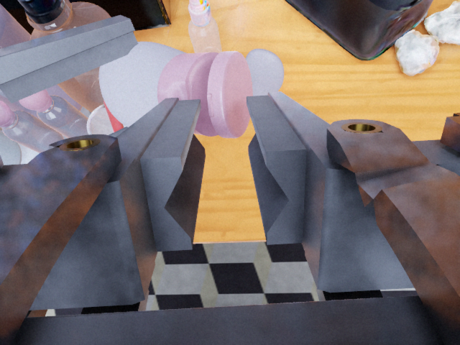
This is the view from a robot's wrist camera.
Question: how far ahead along the gripper direction is the point at (14, 66)
In cm, please. Answer in JSON.
Answer: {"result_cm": 1.8}

Question: how far is the point at (34, 92) away from the gripper tips
In cm, please. Answer in JSON.
Answer: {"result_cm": 7.9}

Question: Sighting down the gripper, is the point at (14, 66) within 4cm of that line? Answer in JSON.
Answer: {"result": false}

Question: how far is the point at (245, 122) in front of gripper along the direction its pointing
In cm, please. Answer in JSON.
Answer: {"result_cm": 1.3}

Question: Tell me the sideways offset of the point at (245, 122) relative to the end effector. In cm, please. Answer in JSON. Count right as positive.
Answer: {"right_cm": 0.8}

